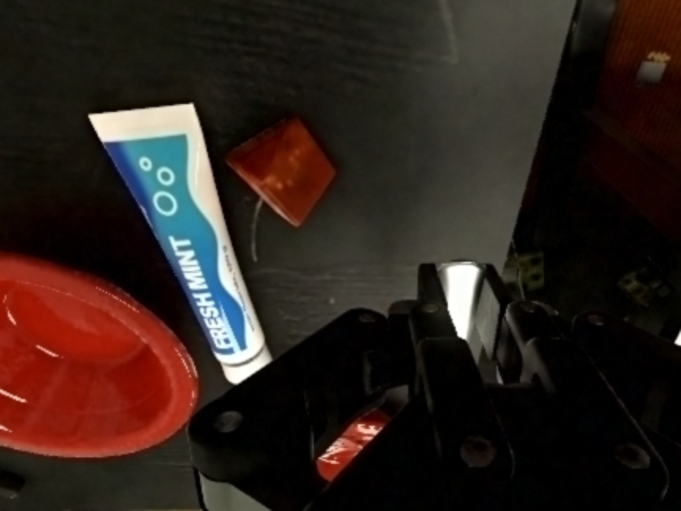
more remote of the surface at (x=483, y=464) and the orange red block near (x=301, y=172) = the orange red block near (x=301, y=172)
depth at the toothpaste tube near (x=224, y=305) = 0.270 m
spatial distance the orange red block near (x=301, y=172) to the surface at (x=612, y=49) = 0.918 m
distance from camera to the surface at (x=620, y=306) = 1.208 m
distance from camera to the surface at (x=612, y=49) = 0.814 m
the toothpaste tube near (x=224, y=305) ↔ the surface at (x=126, y=249) distance = 0.074 m
estimated depth of the surface at (x=440, y=216) = 0.257 m
